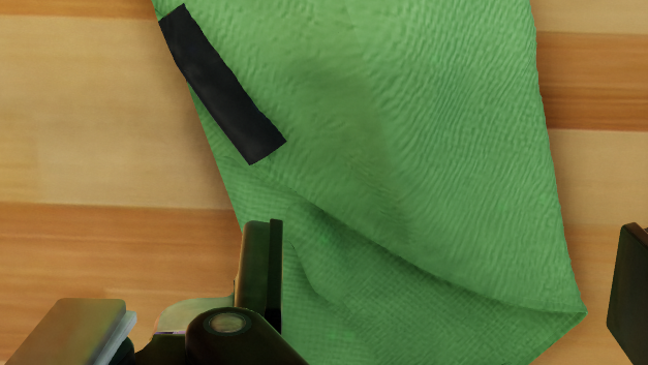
how far to the surface at x=160, y=169 from the fingertips
Answer: approximately 122 millimetres
The gripper must shift which way to line up with the surface at x=462, y=199, left or right?
Answer: right
How far must you still advance to be level with the surface at x=462, y=199?
Answer: approximately 75 millimetres
